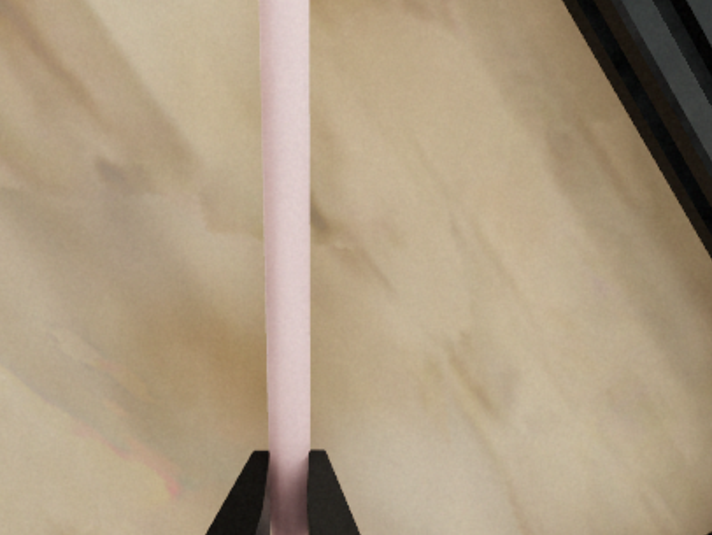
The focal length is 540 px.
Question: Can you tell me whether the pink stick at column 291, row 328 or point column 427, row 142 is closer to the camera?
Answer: The pink stick at column 291, row 328.

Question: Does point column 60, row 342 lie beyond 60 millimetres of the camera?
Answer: Yes.

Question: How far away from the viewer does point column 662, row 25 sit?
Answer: 126 millimetres.

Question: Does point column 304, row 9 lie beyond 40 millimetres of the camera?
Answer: Yes.

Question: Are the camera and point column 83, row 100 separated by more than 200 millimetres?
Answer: No.

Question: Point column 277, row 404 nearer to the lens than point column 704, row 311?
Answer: Yes.

